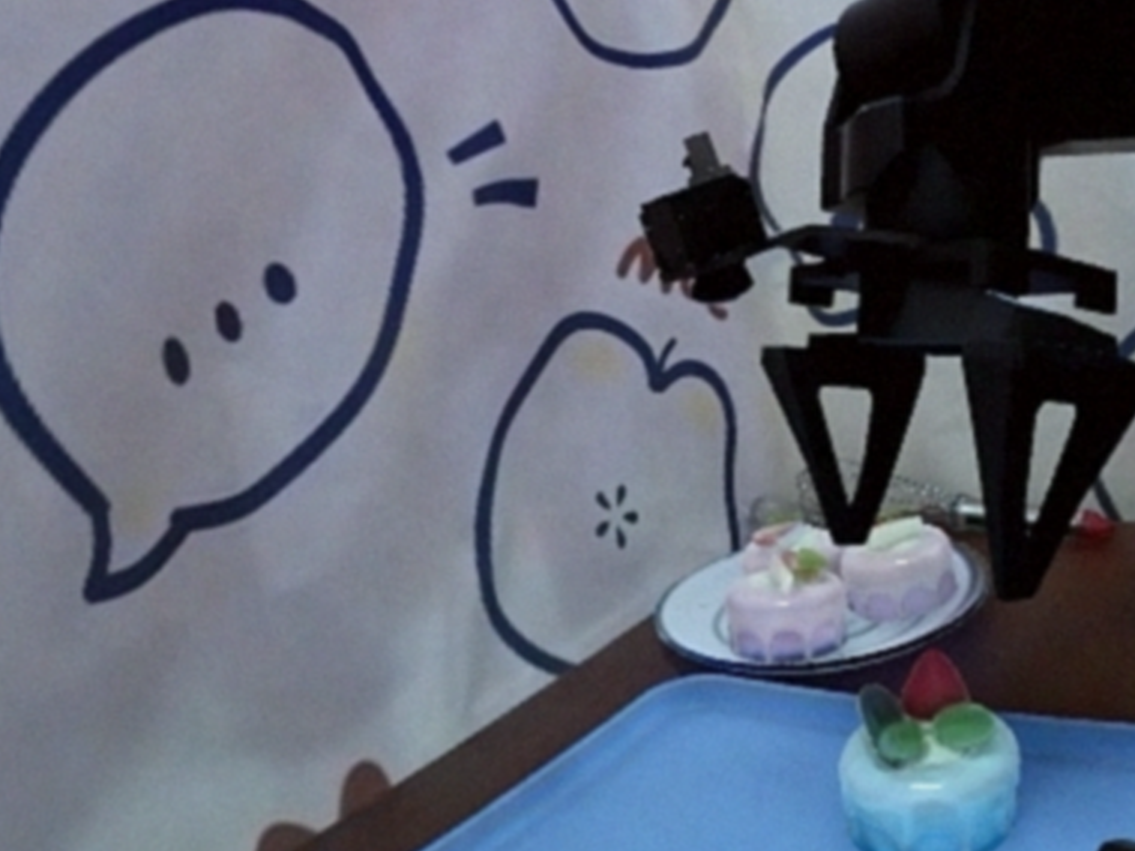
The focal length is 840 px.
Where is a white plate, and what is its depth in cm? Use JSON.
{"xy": [696, 636], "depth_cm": 48.5}
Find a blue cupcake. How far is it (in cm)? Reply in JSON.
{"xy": [932, 774], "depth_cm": 26.3}
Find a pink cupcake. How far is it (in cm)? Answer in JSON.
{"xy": [804, 630], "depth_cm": 42.9}
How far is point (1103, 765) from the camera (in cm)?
29.3
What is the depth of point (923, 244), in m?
0.233
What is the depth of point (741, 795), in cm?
33.5
